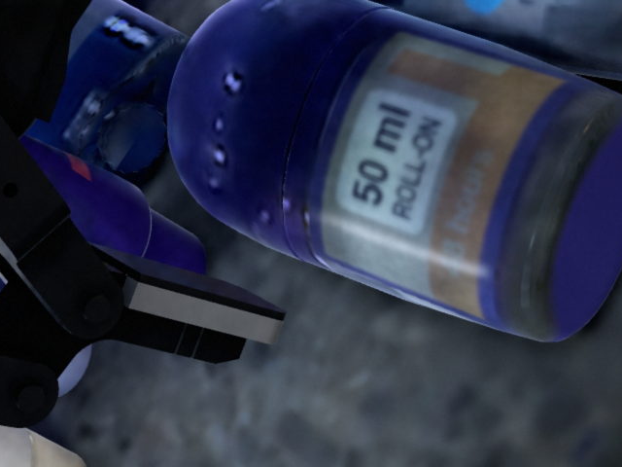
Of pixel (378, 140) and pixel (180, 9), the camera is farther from pixel (180, 9).
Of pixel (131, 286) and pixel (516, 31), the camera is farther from pixel (516, 31).
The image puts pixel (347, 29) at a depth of 298 mm.
